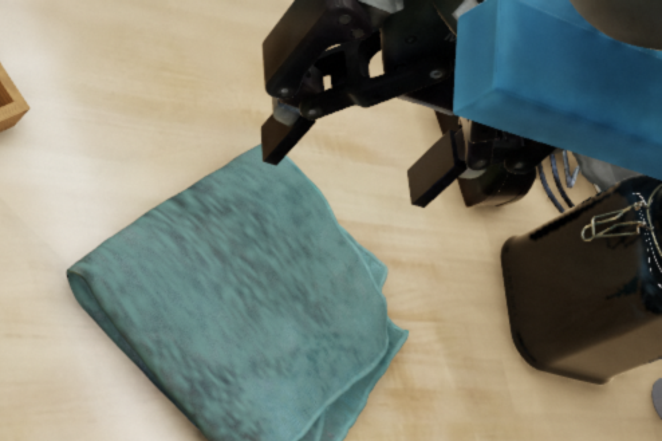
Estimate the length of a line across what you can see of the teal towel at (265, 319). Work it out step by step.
Actual size ≈ 20.4 cm
Edges: (159, 203), (357, 419)
Size in the image = √((357 - 159)² + (419 - 203)²) = 293 px
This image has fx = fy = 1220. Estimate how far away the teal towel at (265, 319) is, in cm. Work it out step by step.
Distance from the camera = focal length × actual size / size in the image = 1220 × 20.4 / 293 = 84.9 cm
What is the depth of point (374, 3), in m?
0.489
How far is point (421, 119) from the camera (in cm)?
102.4
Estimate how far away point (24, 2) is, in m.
0.831
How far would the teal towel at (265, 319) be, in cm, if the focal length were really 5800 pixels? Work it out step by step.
Distance from the camera = focal length × actual size / size in the image = 5800 × 20.4 / 293 = 403.8 cm
